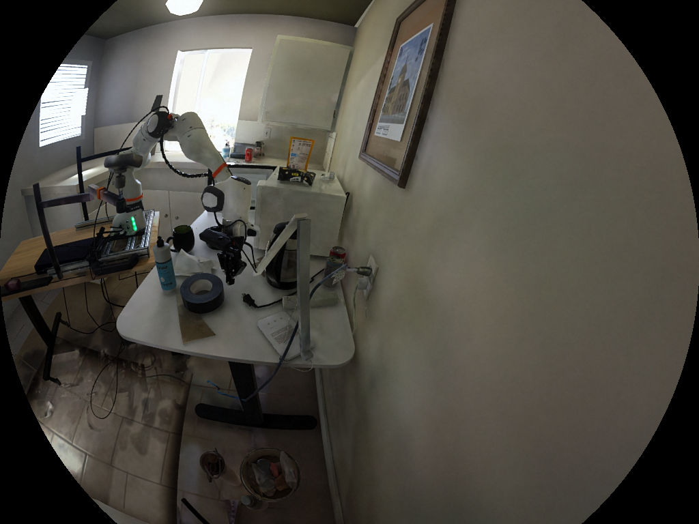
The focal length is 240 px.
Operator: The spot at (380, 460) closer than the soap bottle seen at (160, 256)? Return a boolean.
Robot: true
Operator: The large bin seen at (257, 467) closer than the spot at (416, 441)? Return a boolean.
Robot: false
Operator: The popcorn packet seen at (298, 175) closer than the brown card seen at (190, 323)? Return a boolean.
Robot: false
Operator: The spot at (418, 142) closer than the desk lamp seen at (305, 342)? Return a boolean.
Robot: true
